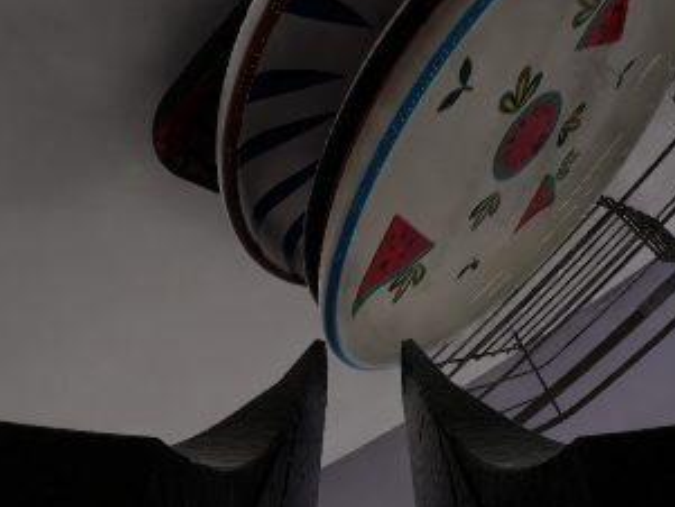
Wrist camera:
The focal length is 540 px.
1. Find the depth of the white plate at (483, 97).
143 millimeters
2. Tell me how far into the scene point (478, 474) sits, measured from the camera.
62 millimeters
3. how far is it the white plate at (483, 97) to point (402, 295)
85 millimeters
